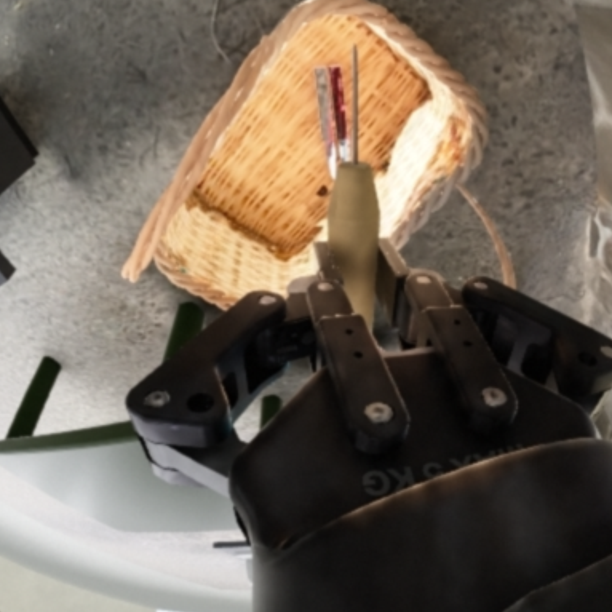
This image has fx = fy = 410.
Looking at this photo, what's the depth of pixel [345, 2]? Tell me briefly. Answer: Roughly 163 mm from the viewpoint.
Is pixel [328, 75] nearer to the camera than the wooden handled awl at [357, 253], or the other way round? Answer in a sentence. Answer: That's the wooden handled awl at [357, 253].
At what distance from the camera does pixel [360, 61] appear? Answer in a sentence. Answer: It's 281 mm away.
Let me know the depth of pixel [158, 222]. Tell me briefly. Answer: 132 mm, roughly.
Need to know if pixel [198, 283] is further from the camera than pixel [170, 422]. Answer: yep
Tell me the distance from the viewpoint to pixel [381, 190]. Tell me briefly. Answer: Maybe 316 mm.
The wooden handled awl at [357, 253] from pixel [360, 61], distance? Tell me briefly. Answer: approx 218 mm
